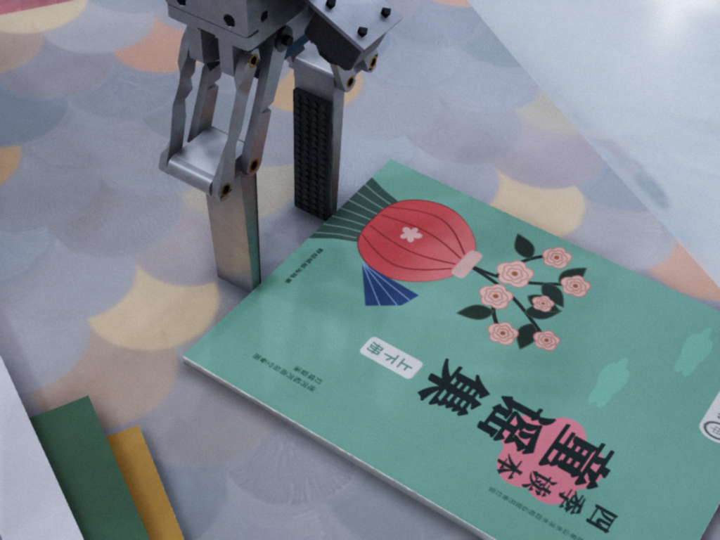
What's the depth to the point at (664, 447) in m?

~0.494 metres.

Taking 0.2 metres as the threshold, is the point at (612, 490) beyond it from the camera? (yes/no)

Yes.

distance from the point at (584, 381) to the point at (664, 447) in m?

~0.045 metres.

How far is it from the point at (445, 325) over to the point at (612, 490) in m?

~0.107 metres.

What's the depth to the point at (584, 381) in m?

~0.517 metres.

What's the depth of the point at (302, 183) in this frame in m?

~0.578 metres.

